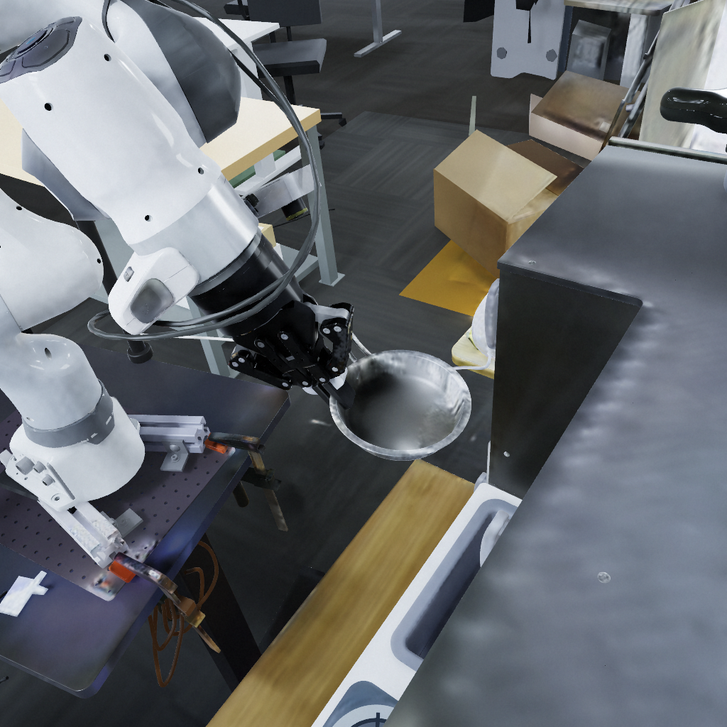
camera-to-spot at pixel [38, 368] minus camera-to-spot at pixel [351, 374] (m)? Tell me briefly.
0.229 meters farther.
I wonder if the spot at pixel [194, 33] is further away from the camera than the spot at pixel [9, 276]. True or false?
False.
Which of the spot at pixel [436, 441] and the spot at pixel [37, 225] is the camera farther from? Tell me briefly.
The spot at pixel [37, 225], by depth.
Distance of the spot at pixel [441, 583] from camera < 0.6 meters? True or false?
False.
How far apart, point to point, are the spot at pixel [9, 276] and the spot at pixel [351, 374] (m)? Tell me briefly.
Roughly 0.450 meters in a straight line.
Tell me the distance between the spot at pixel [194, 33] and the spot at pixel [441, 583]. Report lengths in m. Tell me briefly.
Estimated: 0.639 meters.
